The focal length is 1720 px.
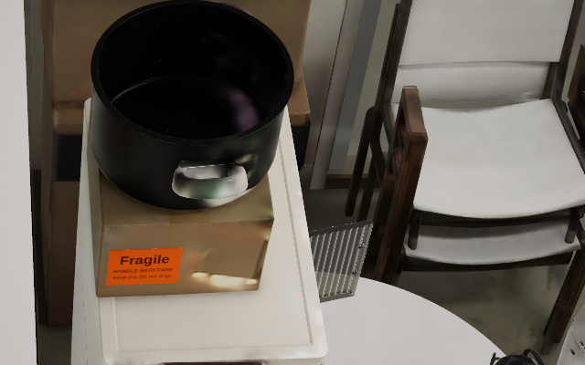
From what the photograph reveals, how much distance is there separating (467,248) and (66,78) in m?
1.008

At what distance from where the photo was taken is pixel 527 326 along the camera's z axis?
4285mm

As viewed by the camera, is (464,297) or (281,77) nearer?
(281,77)

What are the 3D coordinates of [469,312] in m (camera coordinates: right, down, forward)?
(0.441, 0.324, 4.290)

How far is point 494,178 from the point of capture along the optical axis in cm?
385.4

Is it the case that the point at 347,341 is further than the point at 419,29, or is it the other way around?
the point at 419,29

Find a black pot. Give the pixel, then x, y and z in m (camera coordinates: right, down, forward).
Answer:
(239,94), at (-0.071, -0.120, 2.338)

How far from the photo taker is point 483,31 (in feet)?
12.628

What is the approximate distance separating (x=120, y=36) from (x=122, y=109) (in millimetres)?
118

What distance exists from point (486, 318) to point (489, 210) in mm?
572

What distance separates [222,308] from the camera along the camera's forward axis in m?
2.303

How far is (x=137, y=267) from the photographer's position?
7.368 feet

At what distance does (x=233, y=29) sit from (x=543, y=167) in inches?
68.52

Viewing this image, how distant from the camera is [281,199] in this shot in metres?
2.438

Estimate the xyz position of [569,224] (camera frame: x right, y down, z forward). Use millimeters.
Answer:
(625, 96, 3891)

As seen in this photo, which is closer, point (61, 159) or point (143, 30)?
point (143, 30)

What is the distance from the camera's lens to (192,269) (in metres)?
2.268

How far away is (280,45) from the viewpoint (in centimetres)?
221.8
